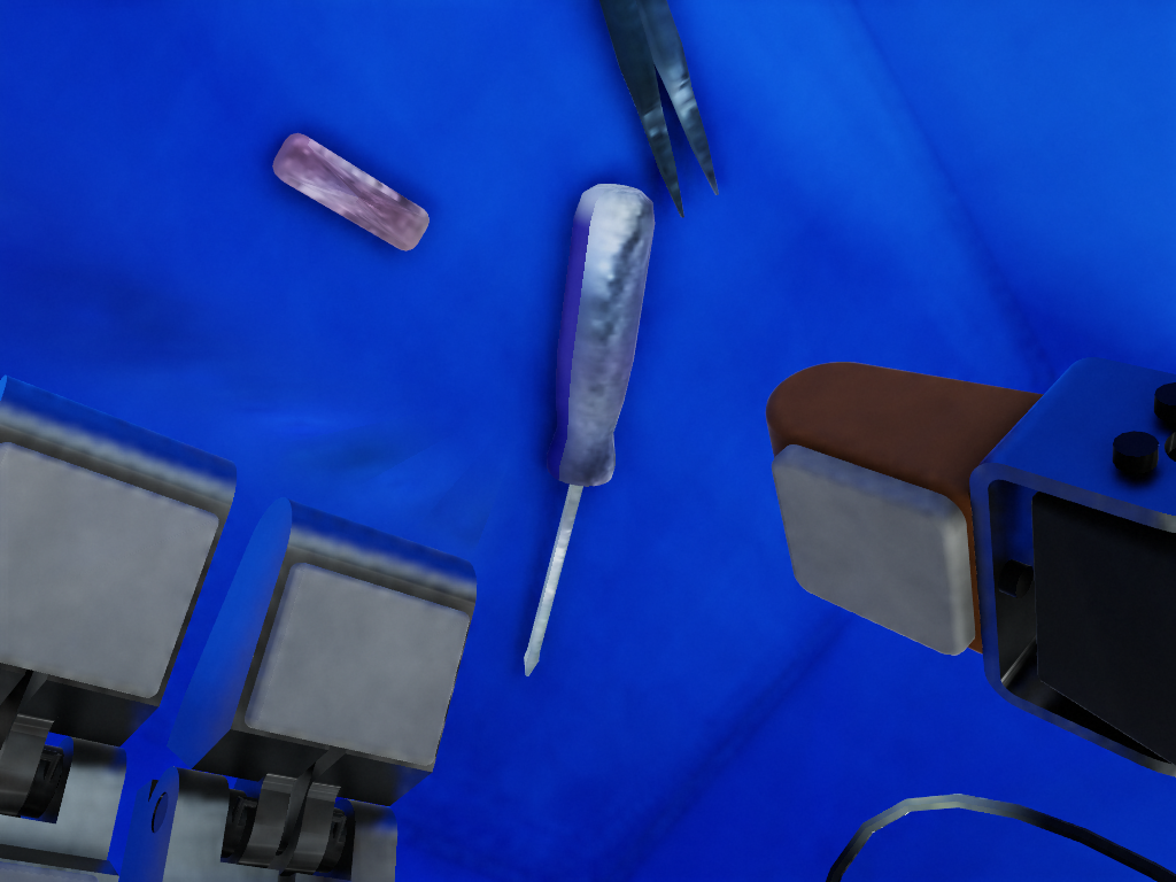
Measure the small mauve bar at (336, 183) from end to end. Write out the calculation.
Real size: about 4.8 cm
Endpoints: (279, 149), (422, 235)
Apparent size = sqrt((422 - 279)^2 + (235 - 149)^2) = 167 px
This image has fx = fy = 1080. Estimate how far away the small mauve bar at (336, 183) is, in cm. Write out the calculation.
Distance from the camera = focal length * real size / apparent size = 1080 * 4.8 / 167 = 31.0 cm
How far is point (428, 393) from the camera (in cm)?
35.6
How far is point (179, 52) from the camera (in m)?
0.28
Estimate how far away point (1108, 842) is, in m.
0.26
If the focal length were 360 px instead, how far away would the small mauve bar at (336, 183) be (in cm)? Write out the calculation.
Distance from the camera = focal length * real size / apparent size = 360 * 4.8 / 167 = 10.3 cm
